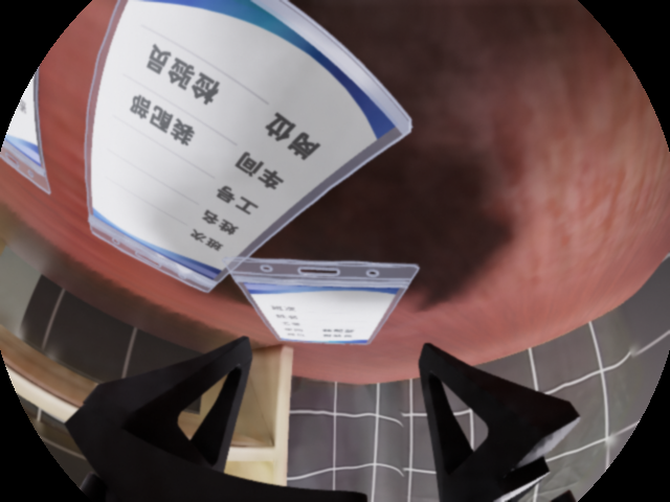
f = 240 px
Prompt: Looking at this photo, what's the depth of the spot at (423, 265) (cm)?
Response: 8.9

Prompt: How far off is the spot at (423, 265) from the spot at (441, 235) (cm)?
Response: 1.8

Prompt: What's the camera's distance to the spot at (441, 235) (cm)?
Response: 7.5

Prompt: Estimate depth: the spot at (589, 165). Give it in cm.
Response: 4.2

Prompt: How big is the depth gap between the spot at (542, 277) and the spot at (561, 225) (cm)?
Response: 3.3

Prompt: Find the depth of the spot at (278, 418). Give it in cm.
Response: 15.3

Prompt: What is the direct line distance between the spot at (542, 277) and the spot at (267, 428) (cm)?
Response: 21.9

Prompt: Give me the depth of the spot at (267, 428). Give it in cm.
Response: 15.2

